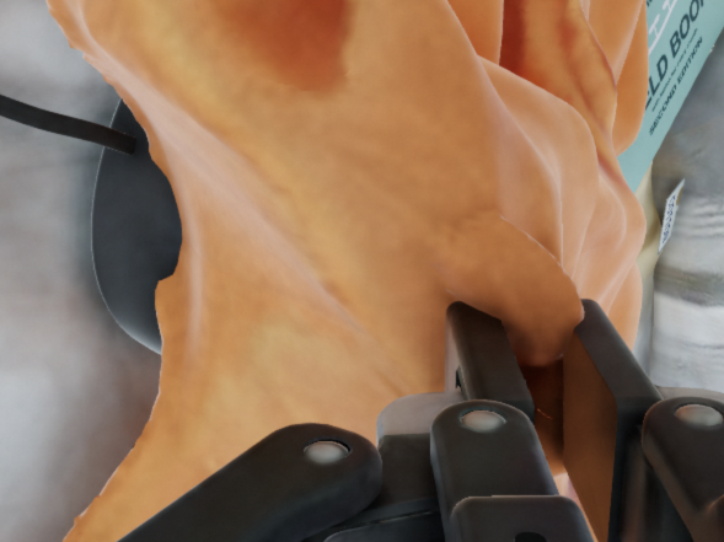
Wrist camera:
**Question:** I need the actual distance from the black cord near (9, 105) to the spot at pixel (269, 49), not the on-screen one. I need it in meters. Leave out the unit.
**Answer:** 0.104

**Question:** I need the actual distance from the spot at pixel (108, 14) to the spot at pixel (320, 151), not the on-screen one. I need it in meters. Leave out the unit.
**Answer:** 0.040

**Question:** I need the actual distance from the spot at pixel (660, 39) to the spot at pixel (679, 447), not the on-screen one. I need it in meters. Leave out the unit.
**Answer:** 0.463

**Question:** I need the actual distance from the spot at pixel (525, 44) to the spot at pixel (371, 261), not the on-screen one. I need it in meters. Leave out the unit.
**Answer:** 0.165

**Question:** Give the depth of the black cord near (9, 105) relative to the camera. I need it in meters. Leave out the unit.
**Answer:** 0.232

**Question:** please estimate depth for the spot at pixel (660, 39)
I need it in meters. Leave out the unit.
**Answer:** 0.545

